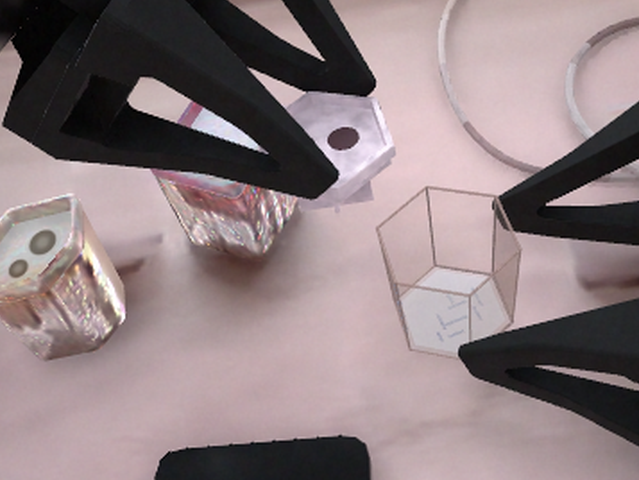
Now find how far the pink glittery container seen at (222, 215) is from the surface at (330, 466). [metres]
It comes to 0.10 meters.
Do you think the surface at (525, 357) or the pink glittery container seen at (222, 215) is closer to the camera?
Pretty sure it's the surface at (525, 357).
How far is the surface at (287, 60) from me, looking through this camera, in metres?
Looks like 0.27 meters.
Camera-to-surface at (330, 466) range, in metres?
It's 0.28 meters away.
If I'm looking through this camera, how far away is the surface at (233, 452), in metres?
Around 0.29 meters.
Find the distance between the surface at (215, 450) and the camera. [metres]
About 0.29 meters from the camera.
How far do you reckon the surface at (215, 450) is from the surface at (110, 31), in metres?
My estimate is 0.15 meters.
From where this photo was taken, how far away is the surface at (76, 317), in metres?
It's roughly 0.31 meters from the lens.
